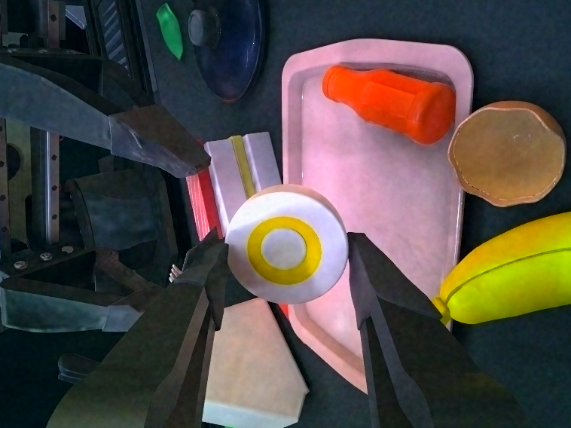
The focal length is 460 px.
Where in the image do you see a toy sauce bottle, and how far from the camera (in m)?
(406,108), 0.213 m

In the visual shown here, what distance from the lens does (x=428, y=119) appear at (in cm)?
20.9

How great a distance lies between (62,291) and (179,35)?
0.347 metres

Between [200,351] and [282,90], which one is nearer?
[200,351]

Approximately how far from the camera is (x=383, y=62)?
24.3cm

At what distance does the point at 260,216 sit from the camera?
0.459 feet

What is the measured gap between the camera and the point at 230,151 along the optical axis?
13.69 inches

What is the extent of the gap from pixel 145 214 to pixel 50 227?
330 millimetres

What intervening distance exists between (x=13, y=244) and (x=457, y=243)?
21.7cm

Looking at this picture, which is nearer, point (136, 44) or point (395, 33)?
point (395, 33)

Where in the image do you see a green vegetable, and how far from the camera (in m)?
(167, 19), 0.464 m

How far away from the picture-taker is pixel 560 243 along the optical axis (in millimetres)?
164

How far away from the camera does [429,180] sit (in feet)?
0.800

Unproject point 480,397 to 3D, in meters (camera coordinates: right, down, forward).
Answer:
(0.038, 0.036, 0.089)

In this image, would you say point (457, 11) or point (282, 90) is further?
point (282, 90)

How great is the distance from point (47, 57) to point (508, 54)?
18.9 centimetres

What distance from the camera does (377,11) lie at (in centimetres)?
25.3

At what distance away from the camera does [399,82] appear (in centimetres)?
22.1

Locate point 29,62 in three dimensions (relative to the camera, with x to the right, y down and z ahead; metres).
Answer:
(-0.094, -0.056, 0.168)
